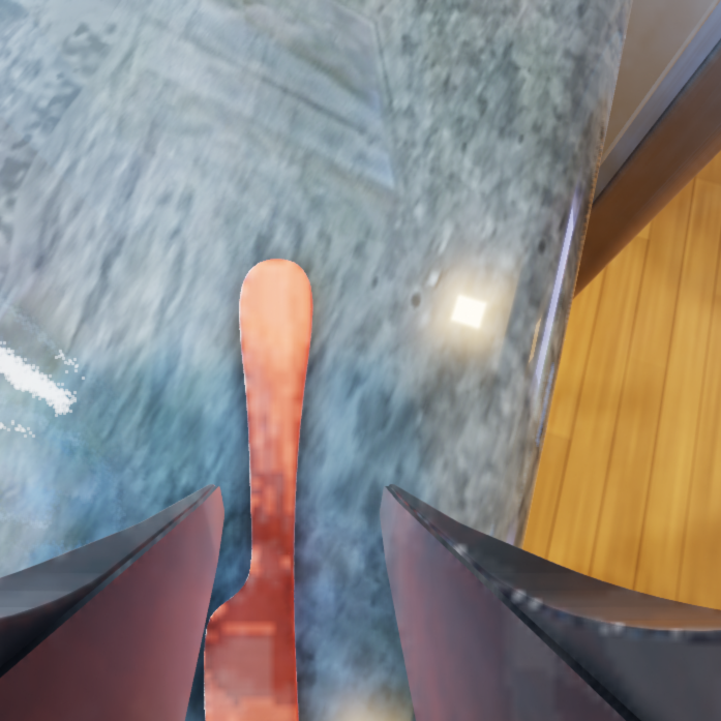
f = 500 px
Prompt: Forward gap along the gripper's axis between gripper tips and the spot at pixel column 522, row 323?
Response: It's 6 centimetres.

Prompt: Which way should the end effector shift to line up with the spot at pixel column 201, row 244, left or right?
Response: I'd say left.

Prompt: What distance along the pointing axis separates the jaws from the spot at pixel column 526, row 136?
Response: Something like 12 centimetres.

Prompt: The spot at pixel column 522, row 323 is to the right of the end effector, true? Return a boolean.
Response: true

